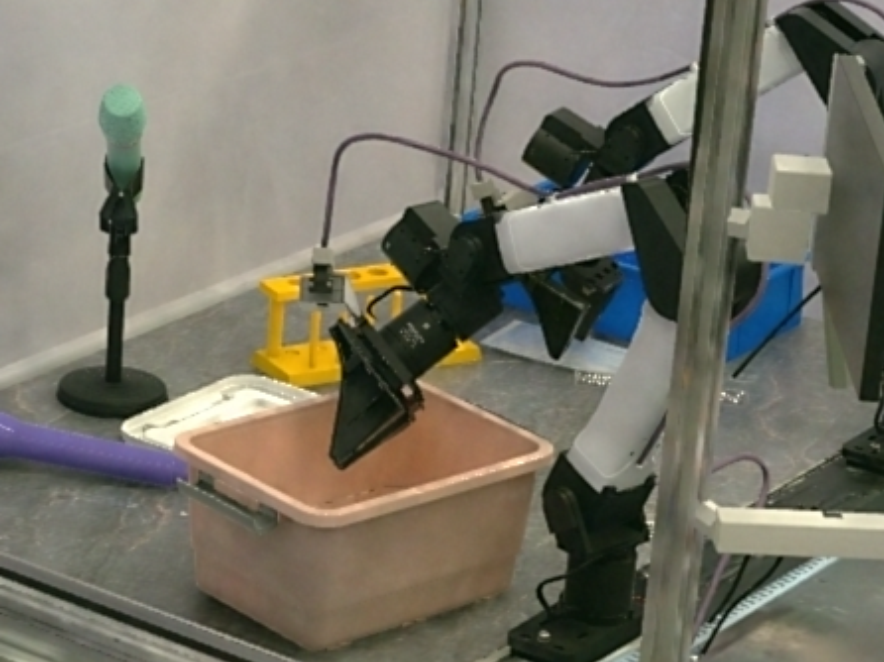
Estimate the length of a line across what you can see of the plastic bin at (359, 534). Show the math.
Actual span ≈ 31.8 cm
Opposite edges: (194, 555), (540, 469)
Span in the image = √((540 - 194)² + (555 - 469)²) = 357 px
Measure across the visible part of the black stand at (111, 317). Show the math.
Actual span ≈ 24.2 cm
Opposite edges: (111, 174), (111, 418)
Span in the image = 418 - 174 = 244 px
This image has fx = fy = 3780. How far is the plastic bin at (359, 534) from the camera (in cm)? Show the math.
Distance = focal length · actual span / span in the image = 3780 · 31.8 / 357 = 336.7 cm
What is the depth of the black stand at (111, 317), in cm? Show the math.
Distance = focal length · actual span / span in the image = 3780 · 24.2 / 244 = 374.9 cm
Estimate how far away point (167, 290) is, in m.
4.057
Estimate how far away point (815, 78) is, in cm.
373.4
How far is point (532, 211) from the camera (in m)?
3.290
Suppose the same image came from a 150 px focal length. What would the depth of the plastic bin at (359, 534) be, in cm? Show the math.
Distance = focal length · actual span / span in the image = 150 · 31.8 / 357 = 13.4 cm
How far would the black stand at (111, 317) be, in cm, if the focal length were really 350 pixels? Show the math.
Distance = focal length · actual span / span in the image = 350 · 24.2 / 244 = 34.7 cm
